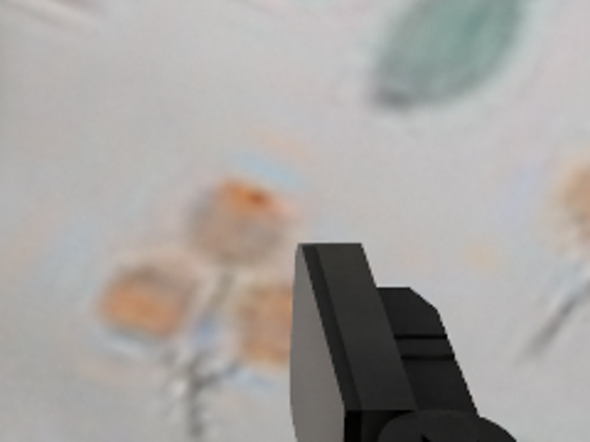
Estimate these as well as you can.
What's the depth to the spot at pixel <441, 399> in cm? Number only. 17.1
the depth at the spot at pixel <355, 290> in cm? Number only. 18.1
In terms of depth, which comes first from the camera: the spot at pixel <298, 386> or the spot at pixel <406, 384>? spot at pixel <406, 384>
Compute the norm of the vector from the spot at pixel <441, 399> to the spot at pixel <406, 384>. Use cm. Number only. 0.7
